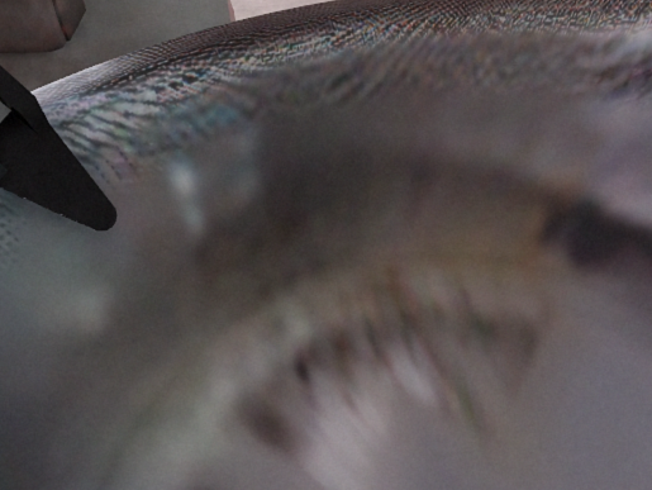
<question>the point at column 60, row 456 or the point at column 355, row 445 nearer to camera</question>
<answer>The point at column 60, row 456.</answer>
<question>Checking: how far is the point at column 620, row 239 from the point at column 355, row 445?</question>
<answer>~14.2 centimetres.</answer>
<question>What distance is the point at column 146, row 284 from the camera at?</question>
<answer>~11.2 centimetres.</answer>
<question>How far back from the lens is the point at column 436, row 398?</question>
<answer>~14.1 centimetres.</answer>
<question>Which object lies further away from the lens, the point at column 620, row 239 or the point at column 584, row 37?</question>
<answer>The point at column 620, row 239.</answer>
